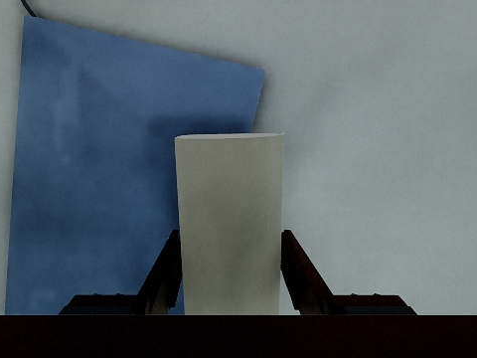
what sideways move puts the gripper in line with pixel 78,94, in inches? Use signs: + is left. +3.7
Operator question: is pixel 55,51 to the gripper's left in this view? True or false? True.
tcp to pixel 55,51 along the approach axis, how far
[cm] 3.0
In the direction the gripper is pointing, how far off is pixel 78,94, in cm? 3.0
